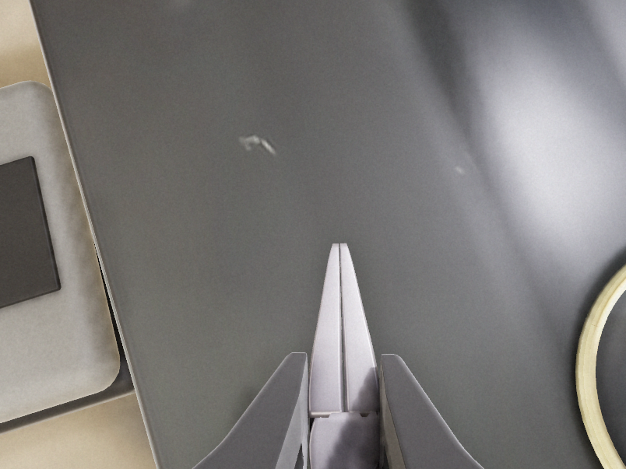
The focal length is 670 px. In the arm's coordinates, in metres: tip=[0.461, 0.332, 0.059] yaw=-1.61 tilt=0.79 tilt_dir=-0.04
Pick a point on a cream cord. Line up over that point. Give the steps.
Cream cord: pixel (582, 369)
Going straight down, the gripper lands at: (345, 389)
Gap right in the image ≈ 0.058 m
Gap up in the image ≈ 0.006 m
Image right, in the arm's axes = (cos(yaw), sin(yaw)) = (cos(-1.61), sin(-1.61)) = (-0.039, -0.999)
Image up, in the arm's axes = (-sin(yaw), cos(yaw)) = (0.999, -0.039)
Move = gap right × image right + gap up × image up = 0.058 × (-0.039, -0.999) + 0.006 × (0.999, -0.039) = (0.004, -0.058) m
New position = tip + move = (0.461, 0.332) + (0.004, -0.058) = (0.465, 0.274) m
Distance to move = √(0.004² + (-0.058)²) = 0.058 m
Lined up already (within 0.02 m)? 0.058 ≥ 0.02, so no
